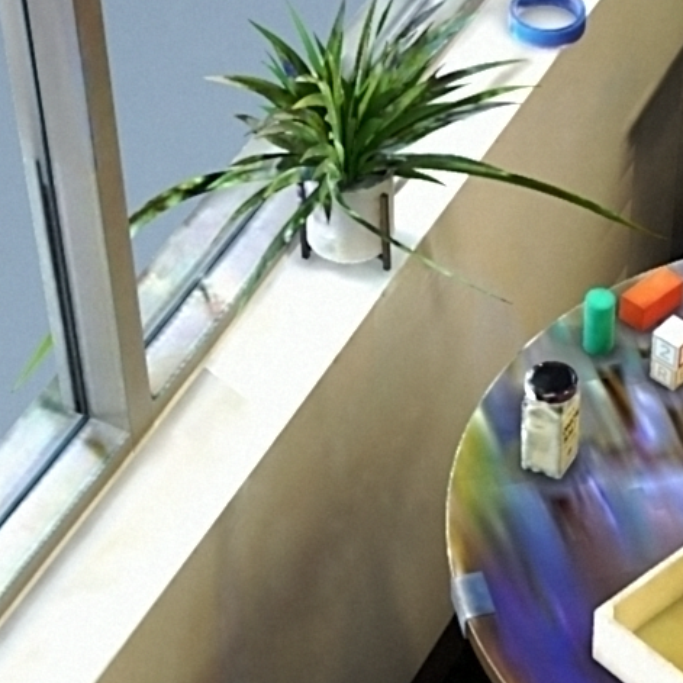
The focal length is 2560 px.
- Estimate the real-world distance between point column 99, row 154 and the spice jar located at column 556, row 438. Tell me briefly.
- Estimated: 1.6 ft.
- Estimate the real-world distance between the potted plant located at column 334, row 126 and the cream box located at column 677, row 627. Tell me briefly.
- Estimated: 2.4 ft.
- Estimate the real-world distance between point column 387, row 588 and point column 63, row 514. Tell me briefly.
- Estimated: 2.3 ft.
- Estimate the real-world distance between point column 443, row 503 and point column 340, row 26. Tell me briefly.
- Estimated: 2.7 ft.
